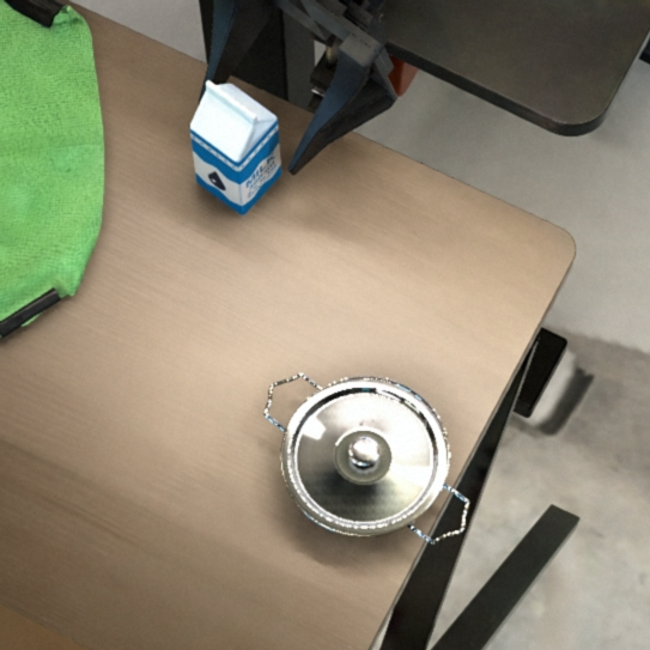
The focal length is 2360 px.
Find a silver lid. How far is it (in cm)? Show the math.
Pixel: (345, 483)
Opposite edges: (306, 400), (421, 515)
Size in the image = sqrt((421 - 306)**2 + (515 - 400)**2) = 163 px
Actual size ~ 9.9 cm
Distance = focal length * actual size / size in the image = 2360 * 9.9 / 163 = 143.3 cm
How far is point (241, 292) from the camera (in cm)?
147.0
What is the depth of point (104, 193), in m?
1.492
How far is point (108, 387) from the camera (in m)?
1.442
